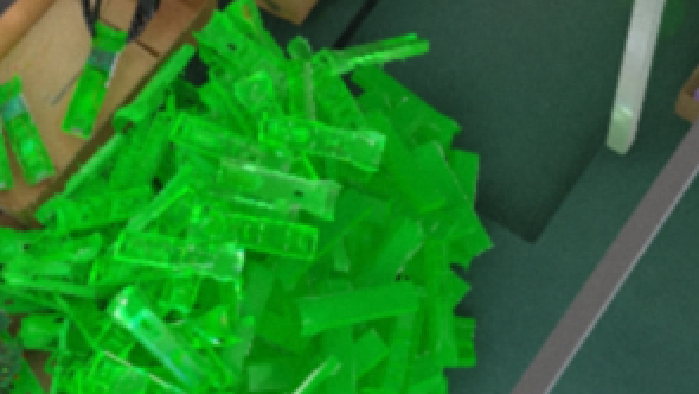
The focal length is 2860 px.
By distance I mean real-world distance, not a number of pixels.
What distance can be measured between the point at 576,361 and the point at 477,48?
0.501 meters

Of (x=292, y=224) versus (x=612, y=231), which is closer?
(x=292, y=224)

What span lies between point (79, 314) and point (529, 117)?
0.719 meters

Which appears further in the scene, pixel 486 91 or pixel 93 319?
pixel 486 91

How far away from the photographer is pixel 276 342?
3.735 metres

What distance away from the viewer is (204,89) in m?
3.868

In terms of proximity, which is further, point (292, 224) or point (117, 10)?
point (117, 10)

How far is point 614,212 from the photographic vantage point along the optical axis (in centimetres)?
392.5

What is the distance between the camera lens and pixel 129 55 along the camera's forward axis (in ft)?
13.164

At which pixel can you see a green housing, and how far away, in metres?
(86, 84), 3.955 metres

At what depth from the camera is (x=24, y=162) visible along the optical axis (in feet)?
12.918

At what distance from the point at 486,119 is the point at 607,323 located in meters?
0.358

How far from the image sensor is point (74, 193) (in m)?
3.879

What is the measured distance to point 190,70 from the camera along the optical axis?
4009 millimetres

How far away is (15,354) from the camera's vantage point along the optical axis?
3816mm

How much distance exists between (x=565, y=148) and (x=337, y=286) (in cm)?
45.8

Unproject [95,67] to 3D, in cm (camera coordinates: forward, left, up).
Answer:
(397.3, 35.2, 18.0)

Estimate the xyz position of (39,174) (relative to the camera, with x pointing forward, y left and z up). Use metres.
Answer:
(3.923, 0.426, 0.031)
